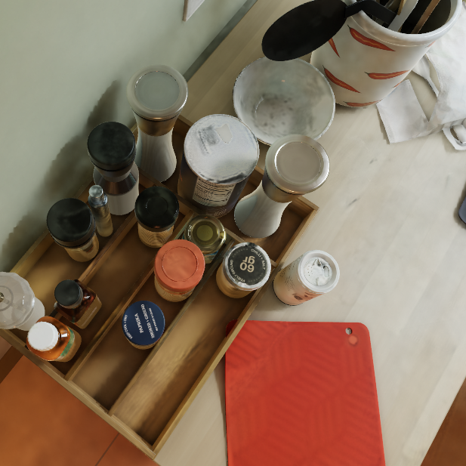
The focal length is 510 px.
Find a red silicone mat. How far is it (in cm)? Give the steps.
Pixel: (330, 432)
Edge pixels: (225, 403), (378, 403)
Apparent size = 378 - 225 = 153 px
True size ≈ 19.0 cm
Distance from the camera = focal length × true size / apparent size = 510 × 19.0 / 153 = 63.3 cm
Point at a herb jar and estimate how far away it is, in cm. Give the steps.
Pixel: (151, 213)
Edge pixels: (135, 216), (178, 216)
Apparent size = 178 - 135 = 43 px
True size ≈ 4.7 cm
Distance from the camera = focal length × true size / apparent size = 510 × 4.7 / 43 = 55.7 cm
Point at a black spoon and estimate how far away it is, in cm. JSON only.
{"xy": [334, 13], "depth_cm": 59.4}
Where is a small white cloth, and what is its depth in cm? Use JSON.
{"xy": [461, 84], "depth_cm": 71.5}
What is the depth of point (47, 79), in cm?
43.4
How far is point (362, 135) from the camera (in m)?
0.74
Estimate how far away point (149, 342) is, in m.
0.53
